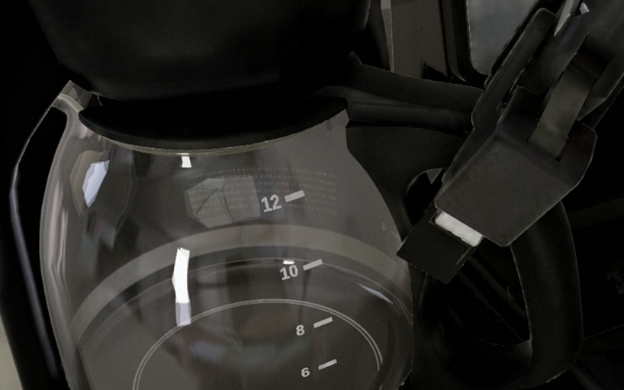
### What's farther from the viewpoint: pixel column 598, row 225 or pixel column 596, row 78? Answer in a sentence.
Pixel column 598, row 225, it's more distant.

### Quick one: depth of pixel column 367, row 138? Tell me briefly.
40.1 centimetres from the camera.

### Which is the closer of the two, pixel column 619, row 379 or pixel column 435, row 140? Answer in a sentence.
Pixel column 435, row 140 is nearer the lens.

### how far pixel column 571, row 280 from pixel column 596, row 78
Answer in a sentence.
That's roughly 10.5 centimetres.

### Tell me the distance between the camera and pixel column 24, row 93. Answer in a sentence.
That's 41.0 centimetres.

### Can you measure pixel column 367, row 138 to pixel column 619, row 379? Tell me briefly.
Roughly 18.3 centimetres in a straight line.

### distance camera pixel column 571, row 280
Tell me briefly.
Roughly 41.7 centimetres from the viewpoint.

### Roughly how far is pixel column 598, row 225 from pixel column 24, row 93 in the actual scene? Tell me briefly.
Straight line: 32.5 centimetres.

